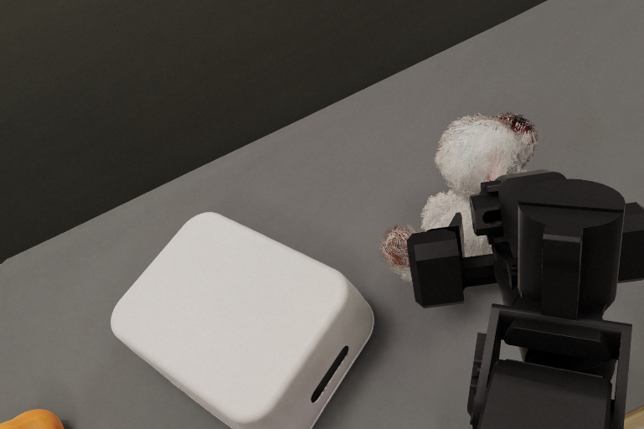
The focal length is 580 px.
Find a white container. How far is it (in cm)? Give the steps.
Location: (245, 287)
Edge pixels: (158, 254), (336, 388)
Apparent span = sqrt((336 - 158)^2 + (388 - 254)^2) = 223 px
Real span ≈ 28.3 cm
Depth = focal length * real span / apparent span = 580 * 28.3 / 223 = 73.6 cm
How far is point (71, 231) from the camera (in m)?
0.95
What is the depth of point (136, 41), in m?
1.44
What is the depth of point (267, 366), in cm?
60.5
